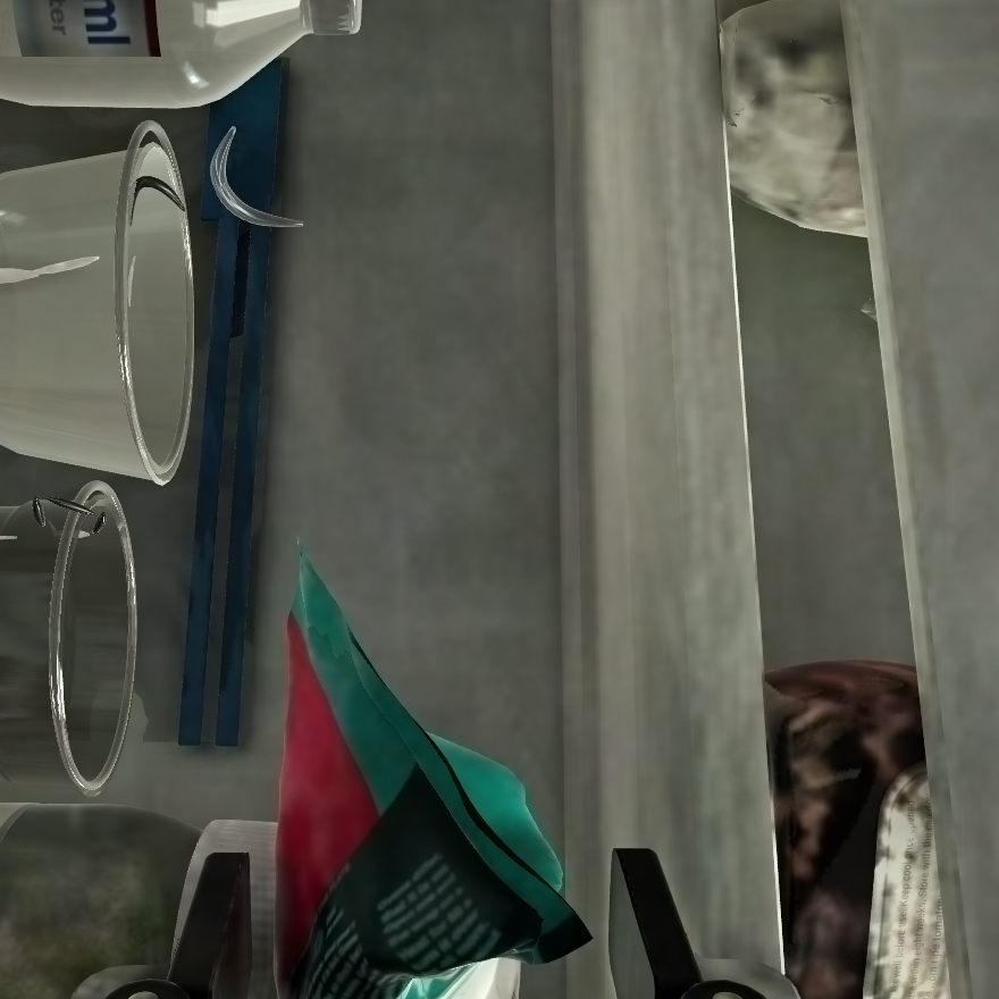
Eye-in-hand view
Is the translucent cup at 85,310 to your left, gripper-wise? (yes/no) yes
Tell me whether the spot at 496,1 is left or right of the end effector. right
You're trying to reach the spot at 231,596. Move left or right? left
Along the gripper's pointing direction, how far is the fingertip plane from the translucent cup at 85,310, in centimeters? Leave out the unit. 8.7
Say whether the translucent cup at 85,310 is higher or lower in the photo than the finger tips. higher
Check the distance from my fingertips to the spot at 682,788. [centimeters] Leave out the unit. 6.0
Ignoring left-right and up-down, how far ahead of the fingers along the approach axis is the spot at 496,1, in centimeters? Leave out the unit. 27.8
